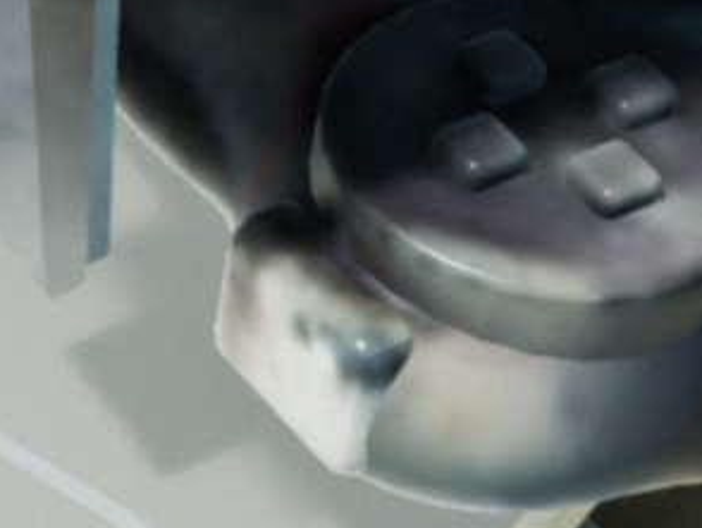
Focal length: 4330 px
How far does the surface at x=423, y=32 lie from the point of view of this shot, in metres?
0.406 m
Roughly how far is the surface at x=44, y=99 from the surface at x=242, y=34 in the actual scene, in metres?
0.039 m
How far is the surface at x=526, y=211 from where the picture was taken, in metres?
0.391 m
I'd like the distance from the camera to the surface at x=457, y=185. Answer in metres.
0.392 m
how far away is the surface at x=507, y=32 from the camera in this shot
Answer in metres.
0.403 m
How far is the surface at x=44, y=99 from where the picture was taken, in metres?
0.377 m
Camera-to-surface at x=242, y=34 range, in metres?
0.412 m
